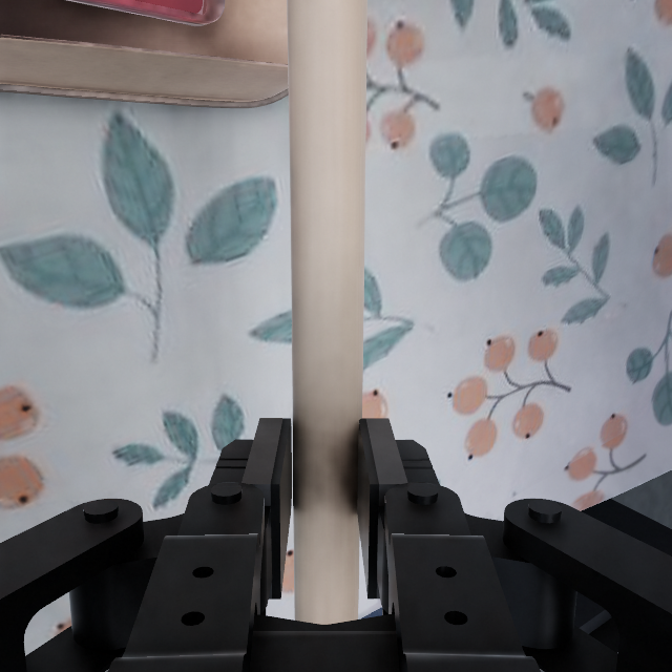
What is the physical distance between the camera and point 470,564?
3.44 inches

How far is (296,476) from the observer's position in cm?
15.7

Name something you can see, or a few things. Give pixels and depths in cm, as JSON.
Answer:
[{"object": "wooden stick", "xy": [327, 122], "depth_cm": 13.7}]

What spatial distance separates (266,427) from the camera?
15.0 centimetres

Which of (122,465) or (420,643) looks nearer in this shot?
(420,643)

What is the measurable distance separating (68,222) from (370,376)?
0.505ft

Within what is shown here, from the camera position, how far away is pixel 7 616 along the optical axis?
89mm

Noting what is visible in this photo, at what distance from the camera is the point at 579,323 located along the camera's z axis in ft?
1.34

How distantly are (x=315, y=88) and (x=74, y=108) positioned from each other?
16.4 centimetres

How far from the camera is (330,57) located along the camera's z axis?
134 millimetres

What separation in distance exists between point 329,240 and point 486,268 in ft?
0.79

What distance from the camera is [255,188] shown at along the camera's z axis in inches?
11.97

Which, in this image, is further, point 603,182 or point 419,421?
point 603,182

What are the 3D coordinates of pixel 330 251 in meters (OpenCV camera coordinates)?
(-0.001, -0.017, 0.142)

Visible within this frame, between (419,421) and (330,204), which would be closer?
(330,204)

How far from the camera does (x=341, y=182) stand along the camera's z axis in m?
0.14

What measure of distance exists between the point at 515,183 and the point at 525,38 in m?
0.07

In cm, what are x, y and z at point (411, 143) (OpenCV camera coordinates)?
(3.5, -8.9, 33.4)
